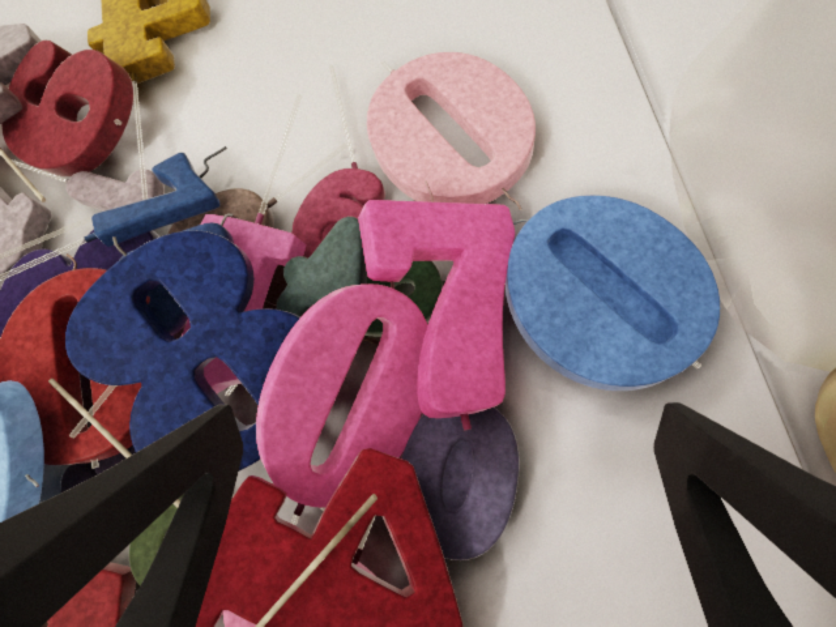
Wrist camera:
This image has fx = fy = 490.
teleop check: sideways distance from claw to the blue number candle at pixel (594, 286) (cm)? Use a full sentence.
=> Relative to the jaws, the side-to-side position of the blue number candle at pixel (594, 286) is 5.4 centimetres right.
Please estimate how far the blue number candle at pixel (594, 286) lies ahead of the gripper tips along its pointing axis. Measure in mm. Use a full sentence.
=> The forward offset of the blue number candle at pixel (594, 286) from the gripper's fingertips along the gripper's axis is 75 millimetres.
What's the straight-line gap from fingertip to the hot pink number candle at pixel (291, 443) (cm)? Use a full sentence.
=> The hot pink number candle at pixel (291, 443) lies roughly 6.1 centimetres from the fingertips.
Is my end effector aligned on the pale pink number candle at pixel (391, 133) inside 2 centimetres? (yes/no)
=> No.
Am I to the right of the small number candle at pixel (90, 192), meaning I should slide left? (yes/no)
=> Yes.
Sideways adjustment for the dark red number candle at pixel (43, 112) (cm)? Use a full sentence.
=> Measured left/right from the fingertips, the dark red number candle at pixel (43, 112) sits 18.5 centimetres left.
